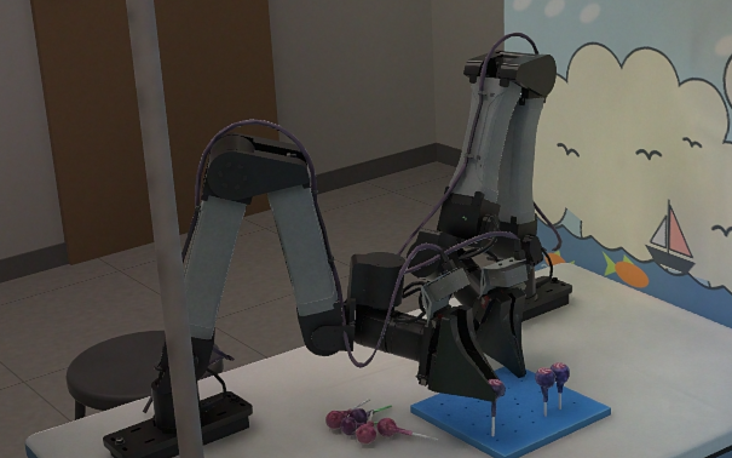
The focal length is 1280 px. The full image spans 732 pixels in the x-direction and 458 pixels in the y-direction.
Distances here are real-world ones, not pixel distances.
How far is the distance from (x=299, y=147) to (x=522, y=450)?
0.483 meters

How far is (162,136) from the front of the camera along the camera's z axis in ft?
3.492

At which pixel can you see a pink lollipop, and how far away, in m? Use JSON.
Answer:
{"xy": [387, 429], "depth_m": 1.706}

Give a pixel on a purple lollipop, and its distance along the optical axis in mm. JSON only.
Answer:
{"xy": [546, 383], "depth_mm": 1698}

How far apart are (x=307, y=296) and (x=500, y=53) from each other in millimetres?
543

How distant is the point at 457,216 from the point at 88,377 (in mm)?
1019

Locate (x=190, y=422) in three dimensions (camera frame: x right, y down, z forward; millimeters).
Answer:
(-158, 174, 1152)

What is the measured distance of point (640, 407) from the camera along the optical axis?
175.8 cm

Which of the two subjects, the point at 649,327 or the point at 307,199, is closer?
the point at 307,199

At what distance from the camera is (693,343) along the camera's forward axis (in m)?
1.939

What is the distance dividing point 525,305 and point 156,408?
641mm

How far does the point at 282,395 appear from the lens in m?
1.851

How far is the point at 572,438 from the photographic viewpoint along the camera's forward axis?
169.0 centimetres

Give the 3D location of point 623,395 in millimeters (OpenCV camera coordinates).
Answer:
(362, 234, 1794)

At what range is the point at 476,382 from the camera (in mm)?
1634

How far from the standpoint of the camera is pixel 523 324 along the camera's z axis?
6.693ft

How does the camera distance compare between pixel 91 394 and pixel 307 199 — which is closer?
pixel 307 199

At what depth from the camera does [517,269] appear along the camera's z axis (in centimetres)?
177.1

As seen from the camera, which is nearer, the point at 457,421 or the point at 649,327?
the point at 457,421
